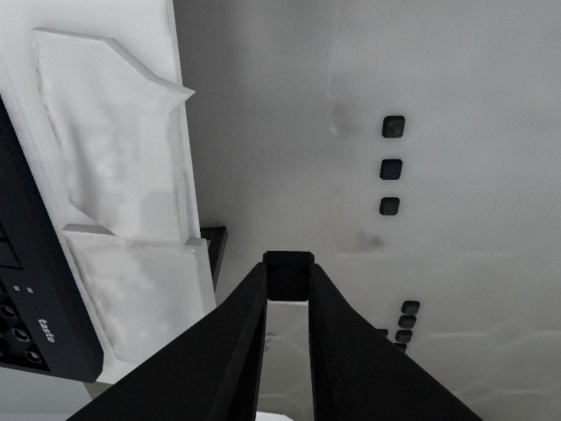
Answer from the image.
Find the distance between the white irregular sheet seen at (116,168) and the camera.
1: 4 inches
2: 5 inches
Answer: 2
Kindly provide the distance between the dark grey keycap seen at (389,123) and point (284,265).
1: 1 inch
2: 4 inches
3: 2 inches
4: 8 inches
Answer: 4
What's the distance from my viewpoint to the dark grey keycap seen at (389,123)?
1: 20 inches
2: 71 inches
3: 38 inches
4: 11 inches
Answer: 4
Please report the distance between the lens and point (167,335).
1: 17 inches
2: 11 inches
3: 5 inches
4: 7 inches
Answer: 4
